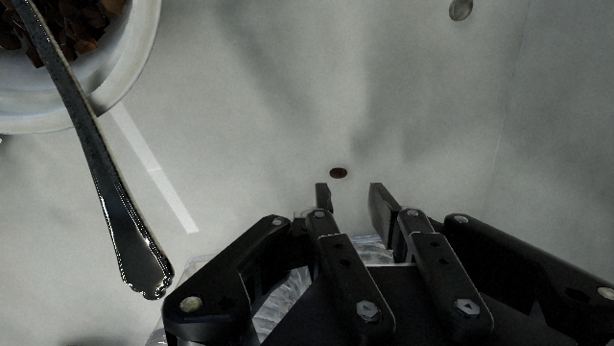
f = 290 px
Query: Next, the distance between the silver spoon at pixel column 133, row 249 and the spot at pixel column 294, row 325. Use centimeters.
Result: about 8.1 centimeters
Query: Next, the distance between the spot at pixel column 237, row 148 and the spot at pixel column 26, row 314. Use centimeters.
Result: about 31.7 centimeters
Query: Next, the distance between the spot at pixel column 296, row 160 and the spot at pixel column 322, row 241. Use centimeters.
Result: about 10.3 centimeters
Query: Next, the distance between the spot at pixel column 269, row 100 and the spot at pixel column 274, row 82. Use centimeters.
Result: about 1.2 centimeters
Query: Is the spot at pixel column 274, row 82 more distant from the camera than 9 centimeters? Reply YES or NO.
Result: YES
